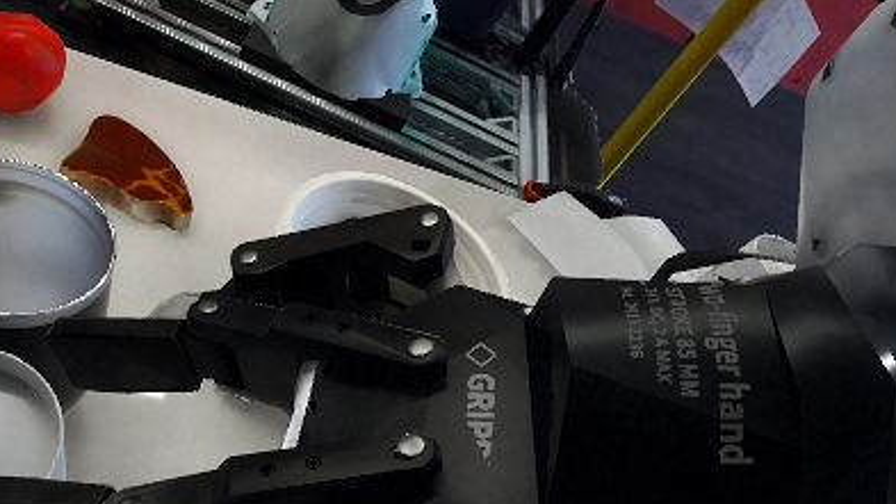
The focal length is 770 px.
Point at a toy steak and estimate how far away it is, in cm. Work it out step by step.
Position in the image: (112, 181)
Opposite edges: (82, 140), (191, 215)
Span in the image = sqrt((191 - 82)^2 + (215 - 140)^2) = 132 px
Real span ≈ 8.3 cm
Distance from the camera = focal length * real span / span in the image = 770 * 8.3 / 132 = 48.4 cm
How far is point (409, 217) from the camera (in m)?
0.202
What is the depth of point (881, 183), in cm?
13.5
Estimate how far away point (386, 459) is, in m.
0.145
